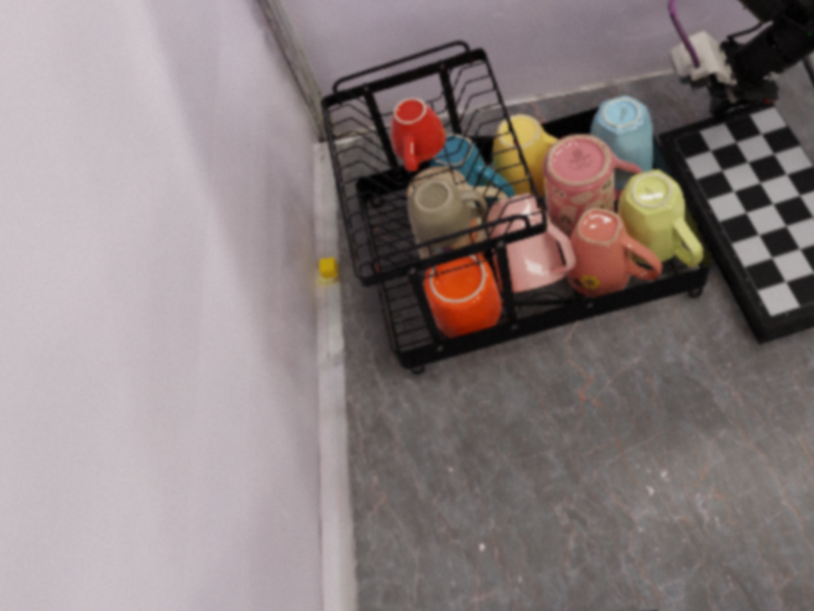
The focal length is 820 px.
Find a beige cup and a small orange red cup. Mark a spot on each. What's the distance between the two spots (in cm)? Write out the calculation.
Beige cup: at (443, 217), depth ≈ 86.4 cm
Small orange red cup: at (418, 133), depth ≈ 93.5 cm
Gap across the image ≈ 10.5 cm
Depth gap = 93.5 - 86.4 = 7.1 cm
Distance = sqrt(gap across the image^2 + depth gap^2) = sqrt(10.5^2 + 7.1^2) = 12.7 cm
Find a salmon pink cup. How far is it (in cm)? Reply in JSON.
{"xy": [608, 235], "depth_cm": 95.5}
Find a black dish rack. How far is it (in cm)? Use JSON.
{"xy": [499, 334], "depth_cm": 100.4}
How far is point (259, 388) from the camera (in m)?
0.86
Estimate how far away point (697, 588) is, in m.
0.88
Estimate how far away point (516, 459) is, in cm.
97.8
